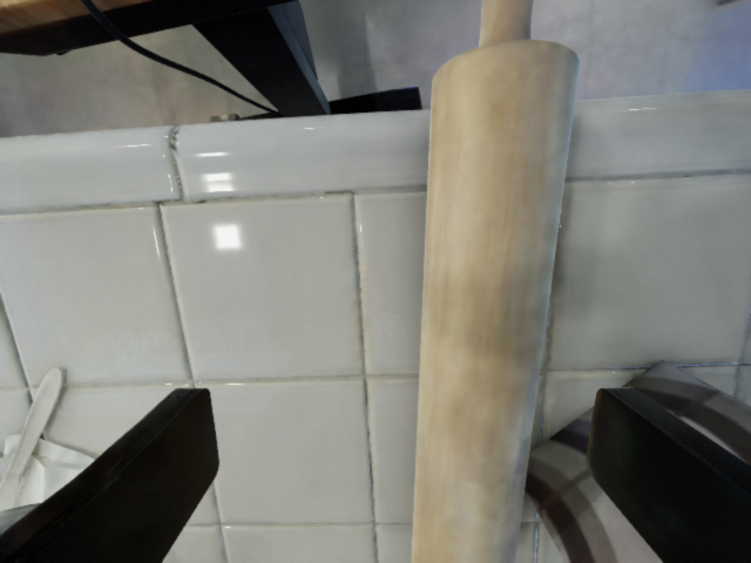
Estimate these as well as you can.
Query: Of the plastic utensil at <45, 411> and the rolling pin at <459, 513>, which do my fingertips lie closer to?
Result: It's the rolling pin that's closer.
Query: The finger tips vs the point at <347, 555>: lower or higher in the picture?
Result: In the picture, the finger tips appear higher than the point at <347, 555>.
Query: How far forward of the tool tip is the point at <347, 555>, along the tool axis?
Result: 103 mm forward.
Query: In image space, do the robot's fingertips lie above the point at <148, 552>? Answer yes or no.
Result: Yes.
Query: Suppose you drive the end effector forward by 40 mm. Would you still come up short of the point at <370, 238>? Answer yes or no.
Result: yes
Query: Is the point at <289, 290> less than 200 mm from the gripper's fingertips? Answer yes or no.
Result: yes
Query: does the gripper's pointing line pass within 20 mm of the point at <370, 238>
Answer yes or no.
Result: no
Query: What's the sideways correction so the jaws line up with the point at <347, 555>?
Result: Around 26 mm to the left.
